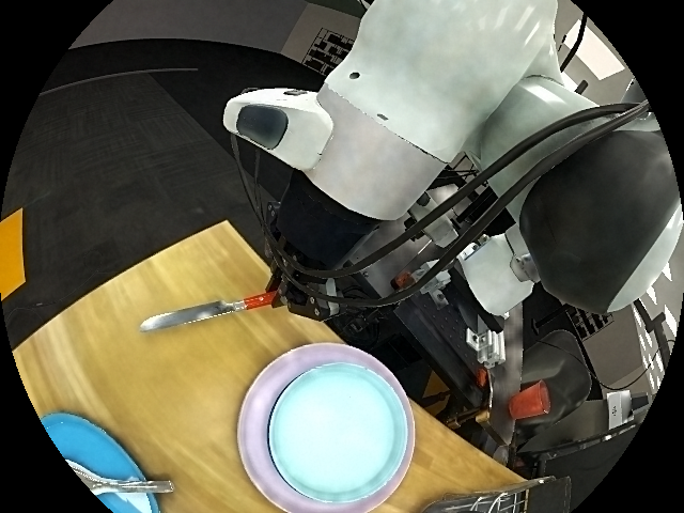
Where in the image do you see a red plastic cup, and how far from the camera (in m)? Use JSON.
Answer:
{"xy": [524, 406], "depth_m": 0.319}

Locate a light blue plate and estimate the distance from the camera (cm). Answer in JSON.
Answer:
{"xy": [344, 448], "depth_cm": 22.4}

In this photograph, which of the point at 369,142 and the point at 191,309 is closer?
the point at 369,142

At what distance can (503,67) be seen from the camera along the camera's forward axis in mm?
61

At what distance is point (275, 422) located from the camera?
0.21 metres

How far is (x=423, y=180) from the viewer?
0.11 metres

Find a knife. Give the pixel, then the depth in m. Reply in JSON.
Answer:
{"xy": [197, 310], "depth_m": 0.213}

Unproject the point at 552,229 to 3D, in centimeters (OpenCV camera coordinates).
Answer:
(8.1, -1.0, 6.5)

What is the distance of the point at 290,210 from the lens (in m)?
0.15

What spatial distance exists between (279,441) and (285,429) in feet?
0.06

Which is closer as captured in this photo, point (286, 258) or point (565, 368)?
point (286, 258)

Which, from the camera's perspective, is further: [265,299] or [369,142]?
[265,299]

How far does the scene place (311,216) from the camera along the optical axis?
0.14 meters

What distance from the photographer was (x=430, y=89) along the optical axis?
7.7 centimetres

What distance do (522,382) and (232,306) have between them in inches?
42.86

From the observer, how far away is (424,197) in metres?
0.15

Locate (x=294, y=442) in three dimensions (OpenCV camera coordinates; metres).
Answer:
(-0.054, 0.211, 0.207)

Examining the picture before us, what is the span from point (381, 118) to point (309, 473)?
32.7 centimetres

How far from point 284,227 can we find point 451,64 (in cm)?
13.6

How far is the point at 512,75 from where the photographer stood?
6.5 cm
